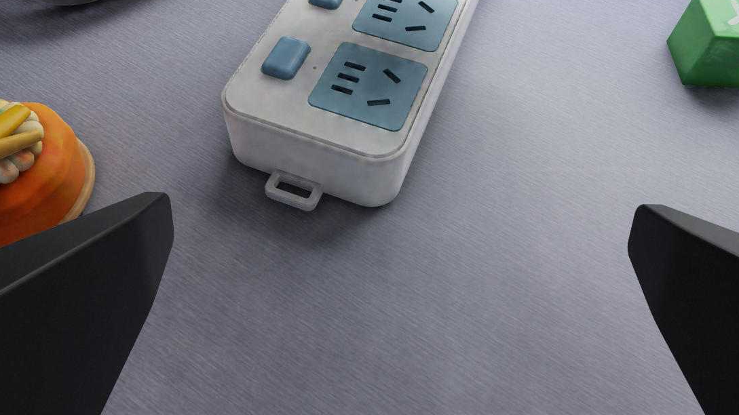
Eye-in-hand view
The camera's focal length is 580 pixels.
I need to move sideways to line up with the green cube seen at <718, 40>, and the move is 0.136 metres to the right.
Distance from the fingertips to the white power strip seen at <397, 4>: 0.147 metres.
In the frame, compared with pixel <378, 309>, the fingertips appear higher.
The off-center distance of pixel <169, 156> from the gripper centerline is 0.083 metres to the left.
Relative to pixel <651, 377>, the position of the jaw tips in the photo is higher.
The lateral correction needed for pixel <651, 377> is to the right.
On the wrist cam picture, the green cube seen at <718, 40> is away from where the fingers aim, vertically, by 0.008 metres up.
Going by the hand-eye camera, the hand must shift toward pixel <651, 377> down.
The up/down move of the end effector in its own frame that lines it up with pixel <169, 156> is 0.032 metres down.
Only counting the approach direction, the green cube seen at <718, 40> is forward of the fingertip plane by 0.144 metres.
